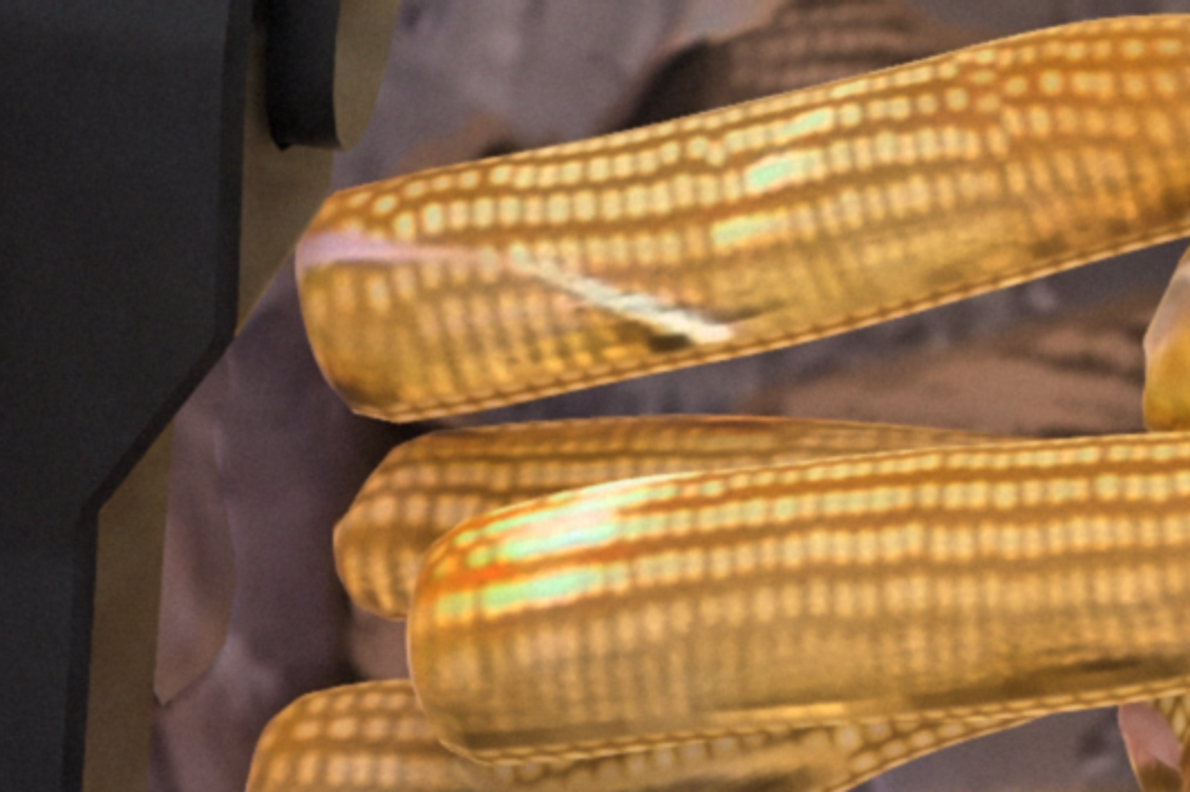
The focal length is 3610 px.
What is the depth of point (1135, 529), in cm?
66.9
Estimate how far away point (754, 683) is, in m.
0.69
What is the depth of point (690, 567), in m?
0.69
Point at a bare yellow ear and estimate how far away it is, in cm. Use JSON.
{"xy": [790, 627], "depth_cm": 68.2}
